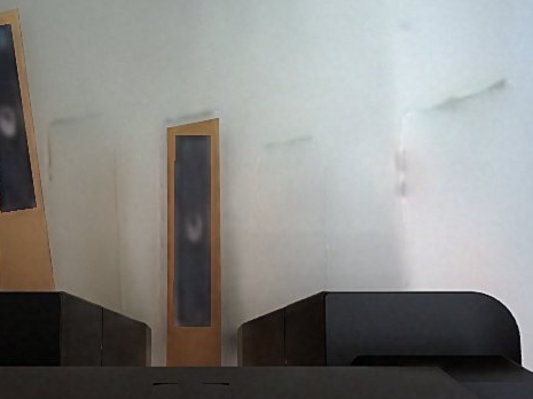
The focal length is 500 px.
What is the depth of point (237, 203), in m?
0.15
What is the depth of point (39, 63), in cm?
15.2
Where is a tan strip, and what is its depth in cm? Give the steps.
Location: (200, 257)
Edges: (167, 242), (220, 242)
Size in pixels = 220 - 167 = 53 px
Physical size: about 1.5 cm
Distance from the camera = focal length * physical size / size in pixels = 500 * 1.5 / 53 = 14.2 cm
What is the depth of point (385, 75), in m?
0.15
